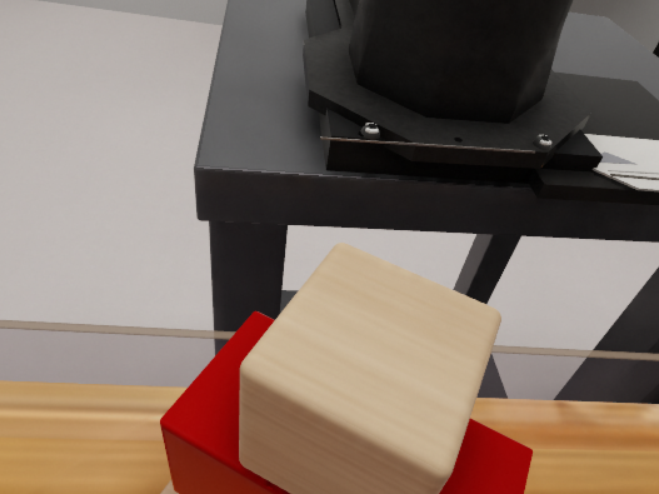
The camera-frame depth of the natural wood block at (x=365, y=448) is 6.2 centimeters.
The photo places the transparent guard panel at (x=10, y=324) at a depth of 15.4 centimeters.
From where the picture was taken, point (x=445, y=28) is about 22.1 centimeters away.
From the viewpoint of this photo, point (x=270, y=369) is 6.4 centimeters away.
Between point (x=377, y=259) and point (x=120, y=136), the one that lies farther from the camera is point (x=120, y=136).
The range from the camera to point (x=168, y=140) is 152.1 centimeters.
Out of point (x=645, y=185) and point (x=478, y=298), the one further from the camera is point (x=478, y=298).
